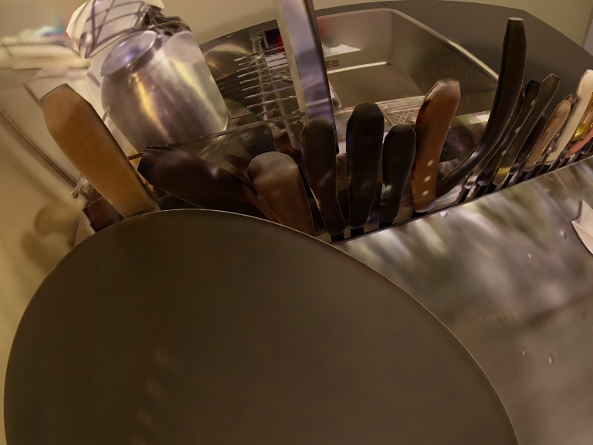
the dark brown knife at (360, 130) depth estimate:
0.14 metres.
3D distance between the wooden utensil at (74, 137) and the orange-brown knife at (444, 97):
0.20 metres.
spatial distance the long black knife at (513, 76) to the dark brown knife at (360, 130):
0.12 metres.
farther object (the orange-brown knife at (444, 97) | the point at (318, 104)):
The point at (318, 104).
further back: the wooden utensil at (74, 137) or the point at (194, 72):
The point at (194, 72).
distance between the point at (443, 218) and the point at (391, 344):
0.19 metres.
depth reading for the long black knife at (513, 76):
0.12 metres.
